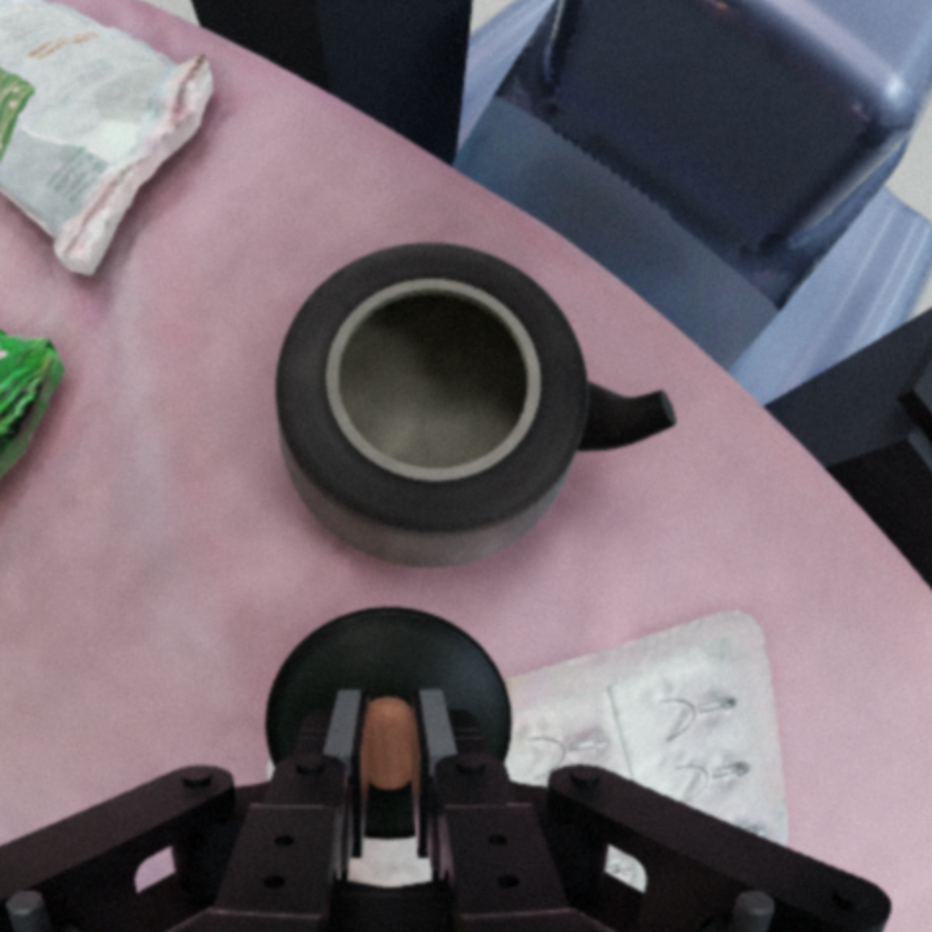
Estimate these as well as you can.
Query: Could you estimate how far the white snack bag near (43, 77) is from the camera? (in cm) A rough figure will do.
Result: I'd say 23 cm.
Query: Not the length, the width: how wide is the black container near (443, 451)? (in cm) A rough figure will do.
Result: Approximately 9 cm.
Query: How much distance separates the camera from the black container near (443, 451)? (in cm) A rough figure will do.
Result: Maybe 23 cm.
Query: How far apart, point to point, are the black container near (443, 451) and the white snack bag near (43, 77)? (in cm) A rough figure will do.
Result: roughly 23 cm
